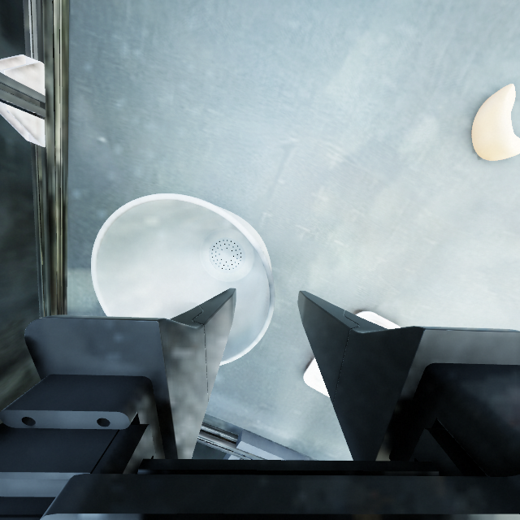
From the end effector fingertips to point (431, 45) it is 26.3 centimeters.
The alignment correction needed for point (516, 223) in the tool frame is 27.2 centimeters to the right and 4.5 centimeters up.
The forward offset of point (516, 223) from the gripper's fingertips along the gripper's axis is 7.5 centimeters.
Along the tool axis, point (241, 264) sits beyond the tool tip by 10.2 centimeters.
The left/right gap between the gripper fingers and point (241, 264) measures 2.7 centimeters to the left.
